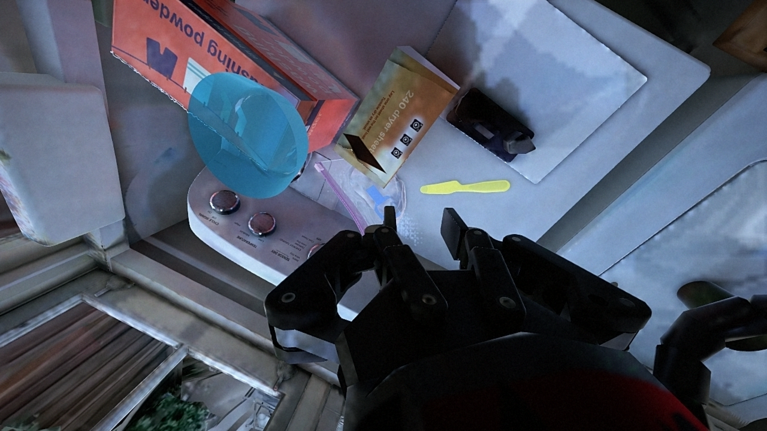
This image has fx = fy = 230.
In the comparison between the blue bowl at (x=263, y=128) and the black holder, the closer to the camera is the blue bowl.
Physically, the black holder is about 13 cm in length.
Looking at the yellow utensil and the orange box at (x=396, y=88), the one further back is the yellow utensil.
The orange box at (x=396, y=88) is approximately 10 cm in width.
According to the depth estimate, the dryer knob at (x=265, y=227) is 47 cm from the camera.
